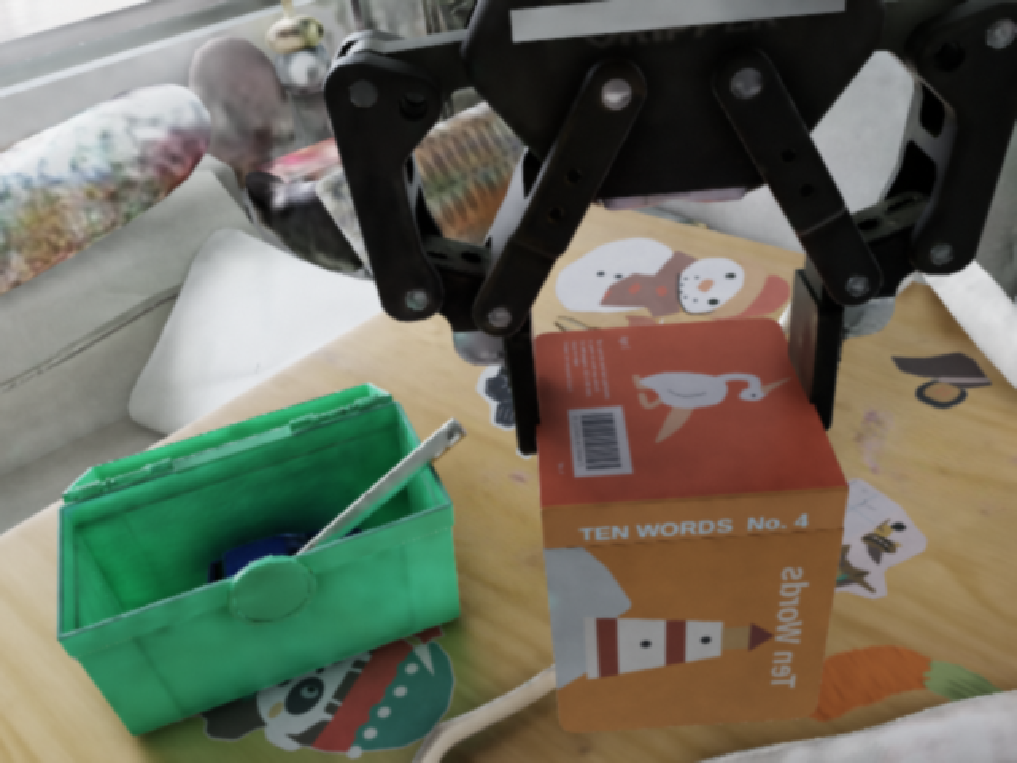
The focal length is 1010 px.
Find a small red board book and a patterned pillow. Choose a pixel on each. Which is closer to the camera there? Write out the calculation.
Small red board book: at (717, 496), depth: about 22.5 cm
Patterned pillow: at (80, 156), depth: about 160.5 cm
Comparison: 22.5 < 160.5
Closer to the camera: small red board book
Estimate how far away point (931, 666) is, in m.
0.355
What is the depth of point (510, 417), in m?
0.510
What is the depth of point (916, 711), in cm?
34.1
